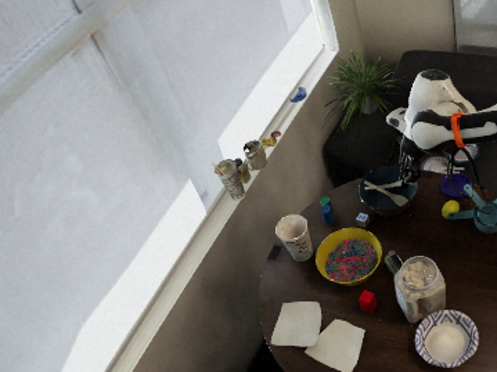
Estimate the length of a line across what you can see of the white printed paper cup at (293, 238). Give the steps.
Real size ≈ 13.2 cm
Edges: (288, 215), (298, 261)
Apparent size = sqrt((298 - 288)^2 + (261 - 215)^2) = 47 px
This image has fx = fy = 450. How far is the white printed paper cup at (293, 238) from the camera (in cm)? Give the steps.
Depth = focal length * real size / apparent size = 450 * 13.2 / 47 = 126.4 cm
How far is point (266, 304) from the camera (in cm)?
119.0
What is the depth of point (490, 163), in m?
2.17
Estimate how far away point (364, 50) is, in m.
2.79
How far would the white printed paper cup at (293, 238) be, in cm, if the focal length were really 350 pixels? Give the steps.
Depth = focal length * real size / apparent size = 350 * 13.2 / 47 = 98.3 cm
